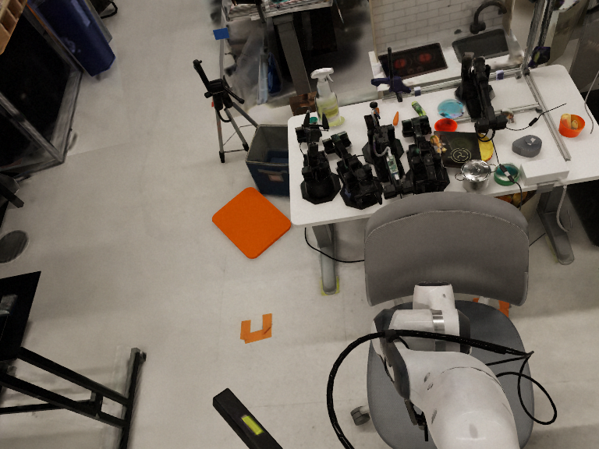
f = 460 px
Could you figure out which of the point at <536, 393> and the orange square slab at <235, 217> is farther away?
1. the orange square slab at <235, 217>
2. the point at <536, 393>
1.
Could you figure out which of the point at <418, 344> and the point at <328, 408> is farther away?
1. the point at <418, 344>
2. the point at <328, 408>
1.
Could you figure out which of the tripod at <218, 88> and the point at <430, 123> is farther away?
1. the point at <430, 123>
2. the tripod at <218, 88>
2.
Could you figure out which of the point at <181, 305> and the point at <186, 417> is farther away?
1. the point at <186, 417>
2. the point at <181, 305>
2.
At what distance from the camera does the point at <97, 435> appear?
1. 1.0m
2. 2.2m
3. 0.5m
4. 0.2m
2.
